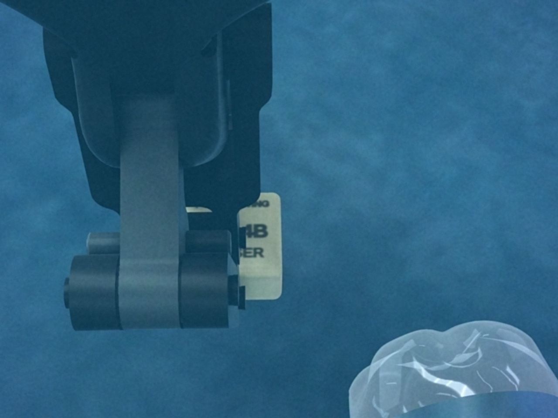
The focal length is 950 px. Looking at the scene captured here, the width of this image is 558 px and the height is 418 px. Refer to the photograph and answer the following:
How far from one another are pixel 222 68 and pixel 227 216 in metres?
0.045

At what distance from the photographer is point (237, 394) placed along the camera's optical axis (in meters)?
0.295

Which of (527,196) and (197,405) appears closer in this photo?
(197,405)

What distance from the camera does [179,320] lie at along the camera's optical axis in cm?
14.6

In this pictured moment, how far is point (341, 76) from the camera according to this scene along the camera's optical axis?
0.362m

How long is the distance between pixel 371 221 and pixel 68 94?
17.5 cm

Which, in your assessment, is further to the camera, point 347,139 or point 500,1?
point 500,1

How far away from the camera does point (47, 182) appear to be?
0.335 meters

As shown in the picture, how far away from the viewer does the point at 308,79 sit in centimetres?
36.1

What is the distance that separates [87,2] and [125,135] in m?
0.027

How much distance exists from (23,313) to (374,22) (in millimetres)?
176

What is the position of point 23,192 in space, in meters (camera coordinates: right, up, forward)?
(-0.089, 0.006, 0.333)

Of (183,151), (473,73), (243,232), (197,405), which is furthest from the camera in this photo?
(473,73)

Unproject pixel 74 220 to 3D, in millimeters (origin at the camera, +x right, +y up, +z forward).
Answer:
(-70, -4, 327)

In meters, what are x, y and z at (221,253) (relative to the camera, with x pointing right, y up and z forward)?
(-0.009, -0.007, 0.149)

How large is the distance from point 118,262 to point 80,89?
27 millimetres

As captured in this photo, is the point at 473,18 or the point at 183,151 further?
the point at 473,18

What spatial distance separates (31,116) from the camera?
1.150ft

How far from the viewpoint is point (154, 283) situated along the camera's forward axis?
0.144 m

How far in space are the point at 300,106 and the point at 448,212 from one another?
0.069 meters

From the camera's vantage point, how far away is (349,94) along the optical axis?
0.358 metres

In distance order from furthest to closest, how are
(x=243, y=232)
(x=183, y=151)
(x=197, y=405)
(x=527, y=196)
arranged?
(x=527, y=196), (x=197, y=405), (x=243, y=232), (x=183, y=151)

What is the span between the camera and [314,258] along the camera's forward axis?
0.320 meters
